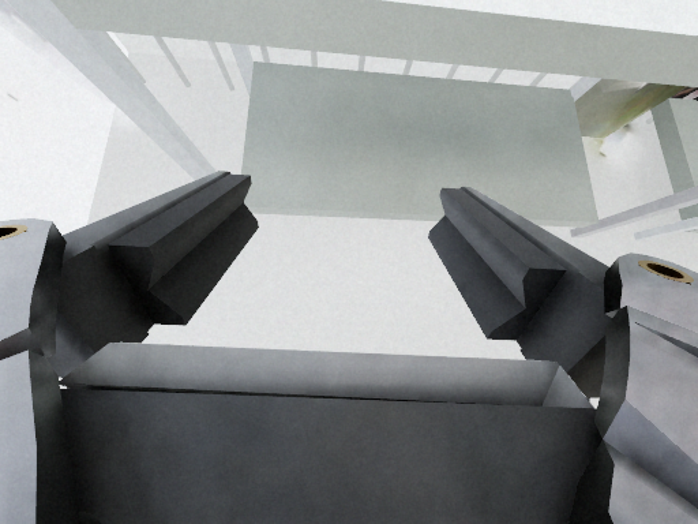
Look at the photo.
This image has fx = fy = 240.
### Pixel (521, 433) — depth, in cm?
2.1 cm

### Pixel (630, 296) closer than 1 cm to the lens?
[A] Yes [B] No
[B]

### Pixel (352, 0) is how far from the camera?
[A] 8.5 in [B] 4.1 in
[A]

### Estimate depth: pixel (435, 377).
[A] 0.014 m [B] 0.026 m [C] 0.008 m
[B]

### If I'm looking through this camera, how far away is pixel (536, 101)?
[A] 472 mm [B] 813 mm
[B]

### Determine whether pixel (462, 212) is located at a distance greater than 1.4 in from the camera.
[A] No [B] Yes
[B]

